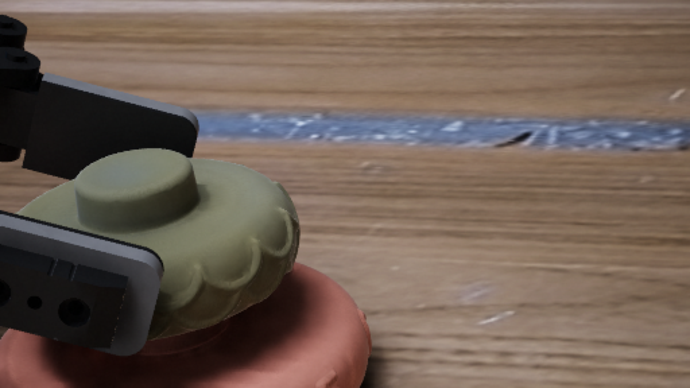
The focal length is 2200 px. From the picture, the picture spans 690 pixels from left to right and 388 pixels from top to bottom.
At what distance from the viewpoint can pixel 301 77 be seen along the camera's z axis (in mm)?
664

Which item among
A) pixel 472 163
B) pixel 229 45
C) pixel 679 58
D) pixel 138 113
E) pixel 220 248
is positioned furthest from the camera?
pixel 229 45

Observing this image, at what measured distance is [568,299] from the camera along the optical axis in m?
0.512

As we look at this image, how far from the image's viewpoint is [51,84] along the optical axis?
500 millimetres

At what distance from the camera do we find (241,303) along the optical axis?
1.499 ft

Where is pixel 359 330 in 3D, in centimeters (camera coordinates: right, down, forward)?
(0.3, 3.0, 48.2)

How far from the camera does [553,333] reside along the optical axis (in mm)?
498

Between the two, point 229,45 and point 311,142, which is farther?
point 229,45

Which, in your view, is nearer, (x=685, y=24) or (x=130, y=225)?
(x=130, y=225)

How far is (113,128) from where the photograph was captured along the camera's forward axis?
1.651ft

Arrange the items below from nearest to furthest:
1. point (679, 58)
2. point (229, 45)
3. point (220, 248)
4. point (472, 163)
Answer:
point (220, 248) → point (472, 163) → point (679, 58) → point (229, 45)

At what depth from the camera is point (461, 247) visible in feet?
1.786

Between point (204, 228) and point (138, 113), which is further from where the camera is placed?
point (138, 113)

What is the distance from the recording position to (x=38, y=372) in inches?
18.69

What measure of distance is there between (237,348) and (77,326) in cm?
5.0

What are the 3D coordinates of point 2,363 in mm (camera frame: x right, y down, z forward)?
(-75, 37, 482)

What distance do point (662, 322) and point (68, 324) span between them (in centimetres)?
14.1

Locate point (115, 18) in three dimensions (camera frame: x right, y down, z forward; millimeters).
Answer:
(-77, -59, 735)

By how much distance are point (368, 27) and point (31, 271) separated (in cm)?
28.4

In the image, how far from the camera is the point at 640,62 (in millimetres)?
640

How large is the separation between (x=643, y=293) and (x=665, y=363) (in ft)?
0.111

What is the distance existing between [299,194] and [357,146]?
1.27 inches

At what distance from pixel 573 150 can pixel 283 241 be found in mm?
146
